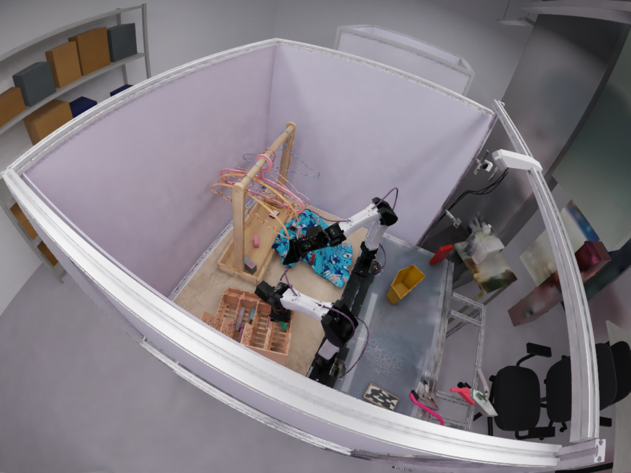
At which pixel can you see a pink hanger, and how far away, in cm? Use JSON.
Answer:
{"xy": [276, 185], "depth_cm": 111.8}

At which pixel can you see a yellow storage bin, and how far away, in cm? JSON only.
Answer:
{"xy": [413, 273], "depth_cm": 139.8}

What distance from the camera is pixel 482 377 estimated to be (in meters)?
1.094

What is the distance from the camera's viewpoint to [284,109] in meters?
1.386

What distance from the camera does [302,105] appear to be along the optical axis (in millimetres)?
1330

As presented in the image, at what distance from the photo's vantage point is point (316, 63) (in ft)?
3.748

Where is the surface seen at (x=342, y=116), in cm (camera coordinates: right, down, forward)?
(13.6, -59.6, 129.3)

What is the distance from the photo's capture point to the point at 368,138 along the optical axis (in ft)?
4.337

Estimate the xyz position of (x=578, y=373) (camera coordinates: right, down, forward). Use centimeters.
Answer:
(33.7, 17.5, 21.0)

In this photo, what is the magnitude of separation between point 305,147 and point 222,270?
31.52 inches

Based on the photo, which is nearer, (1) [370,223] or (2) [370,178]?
(2) [370,178]

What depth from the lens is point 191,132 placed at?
0.923m

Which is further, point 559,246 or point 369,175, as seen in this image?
point 369,175

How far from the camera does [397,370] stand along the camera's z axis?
1.142 m

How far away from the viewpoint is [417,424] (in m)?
0.212

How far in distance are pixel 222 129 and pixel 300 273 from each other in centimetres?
79.7

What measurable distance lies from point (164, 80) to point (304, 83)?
2.472 feet

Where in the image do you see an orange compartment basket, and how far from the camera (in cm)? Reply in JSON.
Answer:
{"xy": [234, 301], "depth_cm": 120.2}

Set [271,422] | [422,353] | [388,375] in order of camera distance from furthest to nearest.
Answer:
[422,353], [388,375], [271,422]

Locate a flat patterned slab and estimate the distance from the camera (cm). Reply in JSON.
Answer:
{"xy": [378, 399], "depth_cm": 103.4}

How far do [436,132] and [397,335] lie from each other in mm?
985
